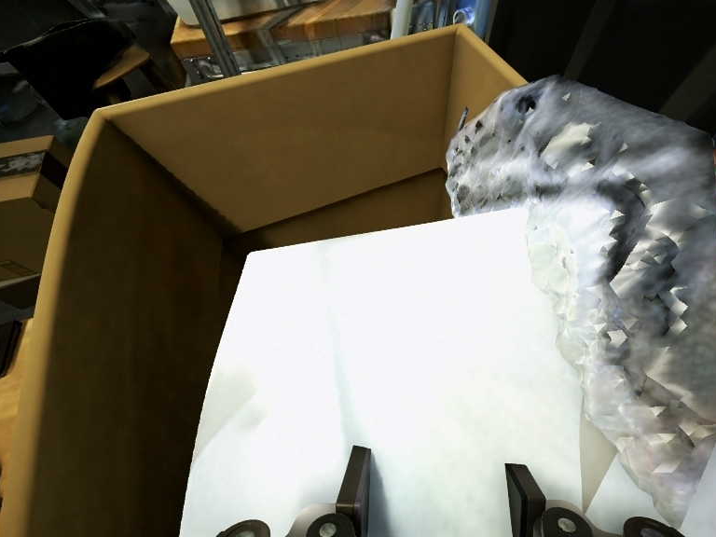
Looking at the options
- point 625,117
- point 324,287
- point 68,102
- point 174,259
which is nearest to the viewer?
point 625,117

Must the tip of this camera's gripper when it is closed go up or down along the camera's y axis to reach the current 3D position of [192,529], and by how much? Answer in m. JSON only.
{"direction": "down", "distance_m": 0.018}

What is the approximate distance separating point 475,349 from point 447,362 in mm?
11

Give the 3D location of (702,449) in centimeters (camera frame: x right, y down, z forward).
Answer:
(9.6, 5.0, 7.6)

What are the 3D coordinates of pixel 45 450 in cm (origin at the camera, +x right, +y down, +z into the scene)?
(-10.1, 6.1, 12.2)

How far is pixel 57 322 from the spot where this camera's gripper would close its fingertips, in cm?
15.8

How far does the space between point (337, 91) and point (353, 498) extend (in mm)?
244

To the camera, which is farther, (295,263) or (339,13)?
(339,13)

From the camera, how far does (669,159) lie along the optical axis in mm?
84

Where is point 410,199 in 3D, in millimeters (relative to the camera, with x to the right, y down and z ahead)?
(67, -81, 371)

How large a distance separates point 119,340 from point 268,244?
0.648 feet

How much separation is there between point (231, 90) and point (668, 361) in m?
0.260

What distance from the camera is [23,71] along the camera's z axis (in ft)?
3.348

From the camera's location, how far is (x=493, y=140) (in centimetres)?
15.5

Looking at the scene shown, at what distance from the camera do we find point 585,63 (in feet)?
1.023

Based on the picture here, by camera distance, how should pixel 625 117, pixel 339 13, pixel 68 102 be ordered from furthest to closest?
pixel 68 102
pixel 339 13
pixel 625 117

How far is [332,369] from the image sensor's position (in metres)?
0.131

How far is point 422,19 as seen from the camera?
0.763 meters

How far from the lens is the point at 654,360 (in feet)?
0.268

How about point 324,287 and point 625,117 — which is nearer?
point 625,117

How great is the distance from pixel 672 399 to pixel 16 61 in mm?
1474

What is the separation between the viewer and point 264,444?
0.126 meters

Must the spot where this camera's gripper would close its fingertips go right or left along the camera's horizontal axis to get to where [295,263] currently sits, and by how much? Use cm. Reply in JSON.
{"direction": "left", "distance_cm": 5.9}

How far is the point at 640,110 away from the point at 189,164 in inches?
10.48

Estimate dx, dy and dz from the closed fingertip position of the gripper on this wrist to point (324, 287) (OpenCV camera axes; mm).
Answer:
(-44, -64, 24)

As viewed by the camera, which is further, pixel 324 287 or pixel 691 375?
pixel 324 287

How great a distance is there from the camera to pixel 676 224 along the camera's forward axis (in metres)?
0.082
